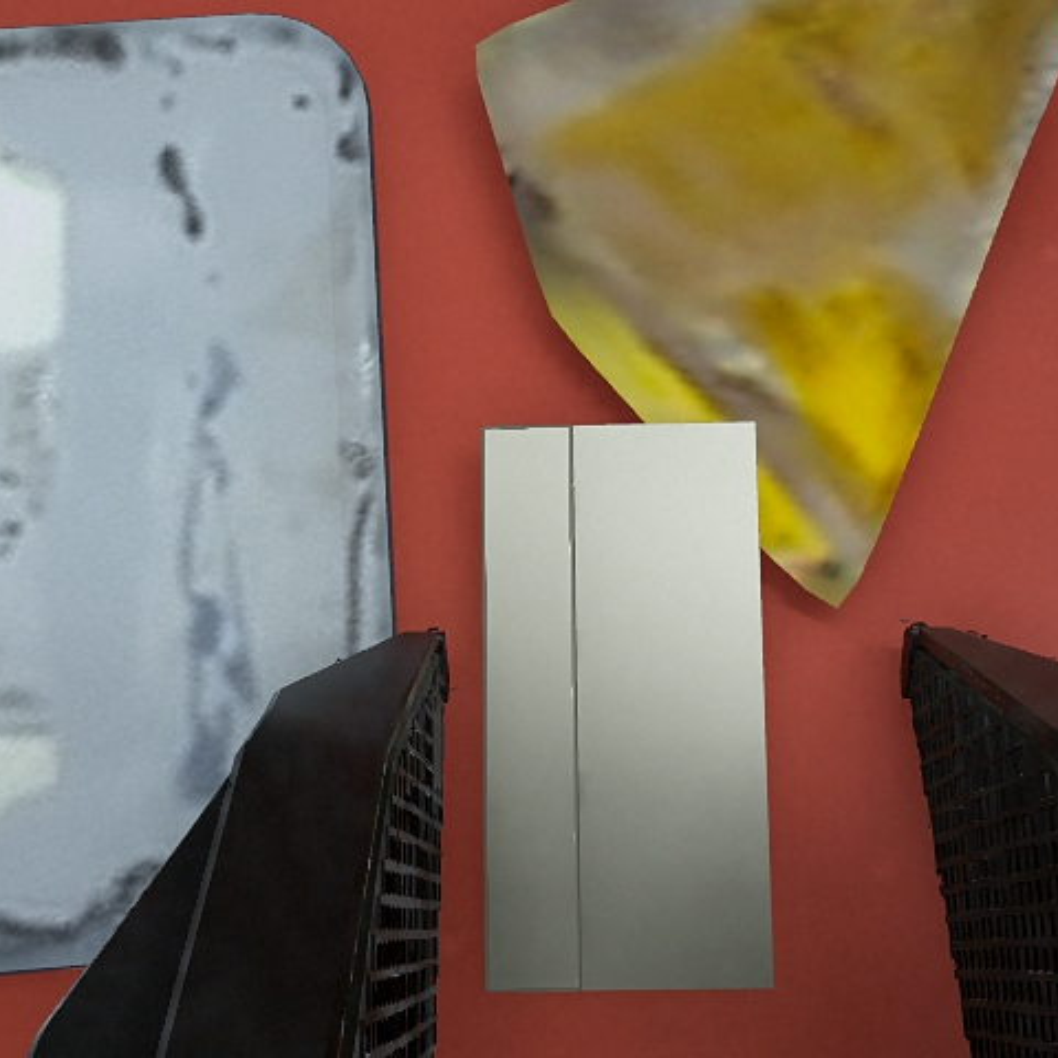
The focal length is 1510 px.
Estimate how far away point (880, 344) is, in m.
0.110
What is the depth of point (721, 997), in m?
0.103
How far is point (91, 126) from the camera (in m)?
0.120
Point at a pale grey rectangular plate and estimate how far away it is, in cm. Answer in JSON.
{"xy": [633, 547], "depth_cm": 10.6}
